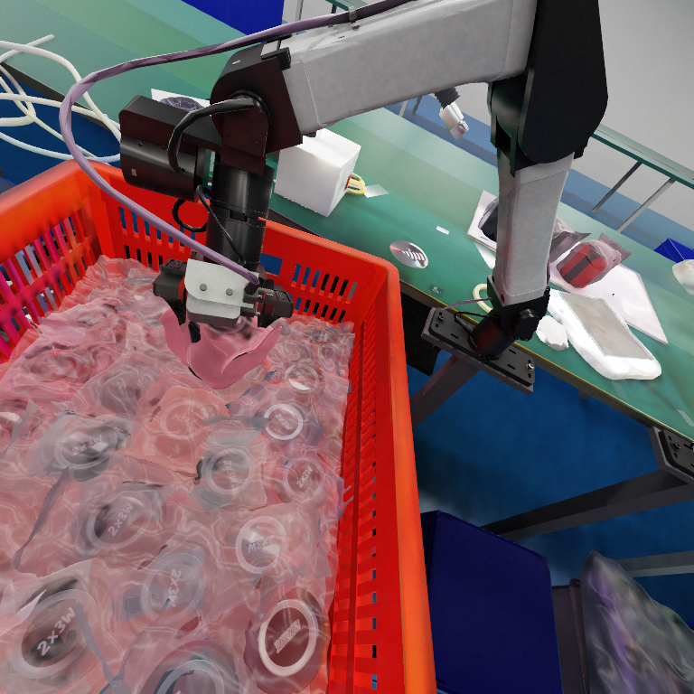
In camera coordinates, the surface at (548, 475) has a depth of 1433 millimetres.
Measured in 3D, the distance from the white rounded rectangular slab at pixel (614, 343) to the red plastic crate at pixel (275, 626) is 828 millimetres.
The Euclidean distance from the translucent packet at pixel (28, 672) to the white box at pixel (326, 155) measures 769 millimetres.
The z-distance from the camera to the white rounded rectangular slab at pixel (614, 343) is 729 millimetres.
